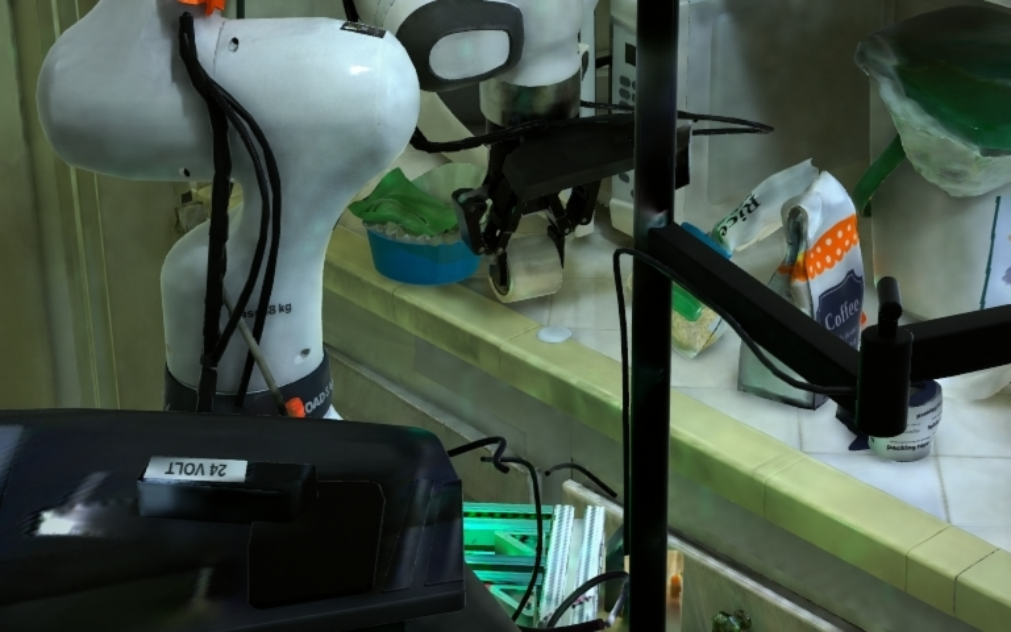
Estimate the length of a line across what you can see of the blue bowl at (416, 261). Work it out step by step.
Physical size ≈ 9.9 cm
Opposite edges: (372, 254), (477, 268)
Apparent size = √((477 - 372)² + (268 - 254)²) = 106 px
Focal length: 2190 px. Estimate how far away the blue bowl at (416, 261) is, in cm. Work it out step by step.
Distance from the camera = focal length · physical size / apparent size = 2190 · 9.9 / 106 = 204.5 cm
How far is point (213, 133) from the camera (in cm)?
141.0
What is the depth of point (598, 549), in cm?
161.3
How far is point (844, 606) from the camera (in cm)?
172.7
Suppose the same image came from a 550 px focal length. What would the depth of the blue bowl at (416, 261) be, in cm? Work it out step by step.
Distance from the camera = focal length · physical size / apparent size = 550 · 9.9 / 106 = 51.4 cm
